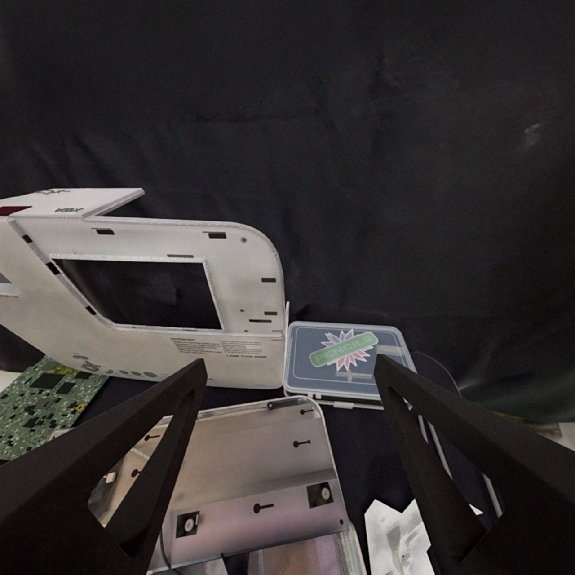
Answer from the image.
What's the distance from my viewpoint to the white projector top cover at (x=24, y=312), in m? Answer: 0.207 metres
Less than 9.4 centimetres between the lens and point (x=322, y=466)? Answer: no
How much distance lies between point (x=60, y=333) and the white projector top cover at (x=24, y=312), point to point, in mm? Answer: 36 millimetres
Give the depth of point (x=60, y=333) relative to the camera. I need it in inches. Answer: 9.0 inches
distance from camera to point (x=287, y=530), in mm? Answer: 153 millimetres
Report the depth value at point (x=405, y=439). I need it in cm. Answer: 8.0 centimetres
